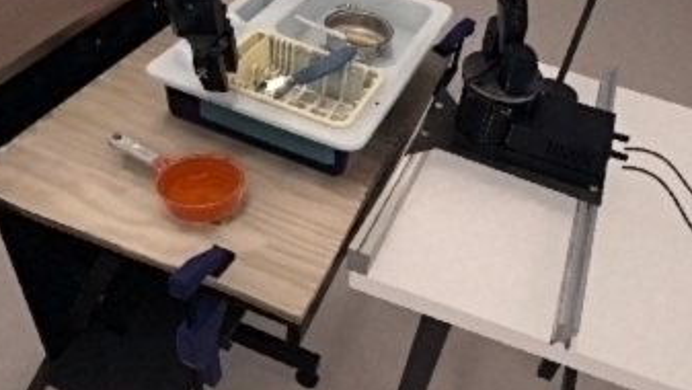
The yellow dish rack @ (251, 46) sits 84.4 centimeters from the camera.
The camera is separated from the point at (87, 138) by 80.0 centimeters.
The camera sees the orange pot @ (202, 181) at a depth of 76.4 centimeters.
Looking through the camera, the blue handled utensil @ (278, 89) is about 80.3 centimeters away.
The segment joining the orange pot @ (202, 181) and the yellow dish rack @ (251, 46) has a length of 19.6 centimeters.
